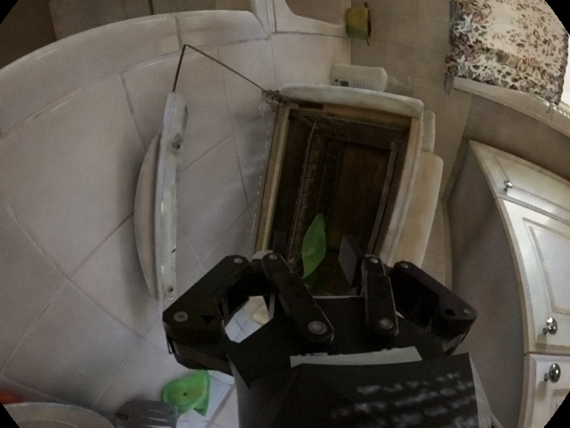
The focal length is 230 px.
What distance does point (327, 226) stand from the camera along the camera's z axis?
50.5 cm

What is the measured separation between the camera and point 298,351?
0.067 metres

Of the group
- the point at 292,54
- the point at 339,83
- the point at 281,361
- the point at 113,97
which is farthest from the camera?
the point at 339,83

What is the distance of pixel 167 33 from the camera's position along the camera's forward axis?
0.133m

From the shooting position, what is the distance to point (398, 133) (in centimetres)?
25.4

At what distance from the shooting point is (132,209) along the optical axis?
161 millimetres

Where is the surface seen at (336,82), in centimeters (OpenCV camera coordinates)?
(13.3, -33.6, 52.4)

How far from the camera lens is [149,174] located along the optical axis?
0.146m

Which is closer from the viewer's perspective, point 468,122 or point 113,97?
point 113,97

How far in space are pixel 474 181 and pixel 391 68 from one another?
0.470 metres

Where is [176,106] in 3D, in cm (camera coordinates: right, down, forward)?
(-7.2, -7.1, 13.2)

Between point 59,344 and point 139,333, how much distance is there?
0.300ft

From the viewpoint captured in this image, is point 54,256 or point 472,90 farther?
point 472,90

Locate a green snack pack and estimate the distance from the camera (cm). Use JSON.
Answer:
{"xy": [312, 243], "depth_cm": 34.7}

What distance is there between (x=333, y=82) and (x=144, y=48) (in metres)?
0.513

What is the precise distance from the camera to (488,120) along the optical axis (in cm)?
57.1

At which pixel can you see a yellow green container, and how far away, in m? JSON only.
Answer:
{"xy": [358, 23], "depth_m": 0.498}

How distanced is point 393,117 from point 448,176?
0.775m

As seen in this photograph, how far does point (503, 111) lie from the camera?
1.688 ft
